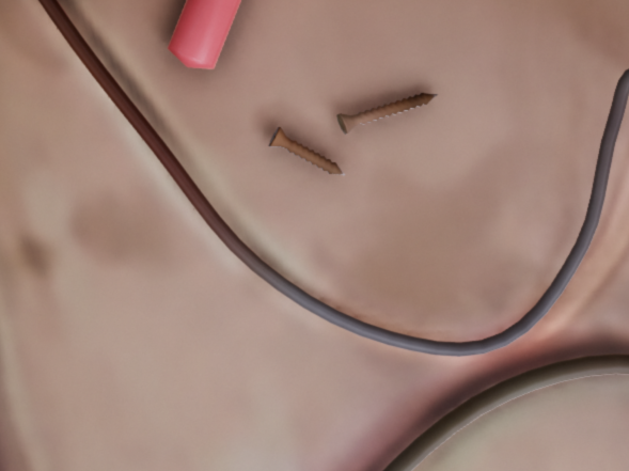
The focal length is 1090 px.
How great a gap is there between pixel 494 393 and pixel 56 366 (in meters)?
0.117

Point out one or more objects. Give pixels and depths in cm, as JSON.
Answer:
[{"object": "stray screw", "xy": [302, 151], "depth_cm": 29.3}, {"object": "brown screw", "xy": [384, 110], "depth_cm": 29.6}]

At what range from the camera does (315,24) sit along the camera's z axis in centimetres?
29.7

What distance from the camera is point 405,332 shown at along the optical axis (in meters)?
0.301

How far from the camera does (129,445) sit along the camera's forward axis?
0.960 ft

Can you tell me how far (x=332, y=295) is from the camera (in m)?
0.299

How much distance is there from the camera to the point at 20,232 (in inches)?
11.37

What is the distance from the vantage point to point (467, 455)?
0.304m

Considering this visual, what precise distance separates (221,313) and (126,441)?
43 millimetres

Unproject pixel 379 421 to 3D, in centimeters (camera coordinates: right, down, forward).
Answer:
(1.8, 5.2, 30.1)

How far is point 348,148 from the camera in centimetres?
29.9

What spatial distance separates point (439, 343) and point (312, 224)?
0.048 metres

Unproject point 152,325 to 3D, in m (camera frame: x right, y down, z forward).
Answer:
(-0.044, 0.024, 0.293)

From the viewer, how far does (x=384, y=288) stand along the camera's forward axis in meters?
0.301

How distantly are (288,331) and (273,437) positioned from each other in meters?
0.029
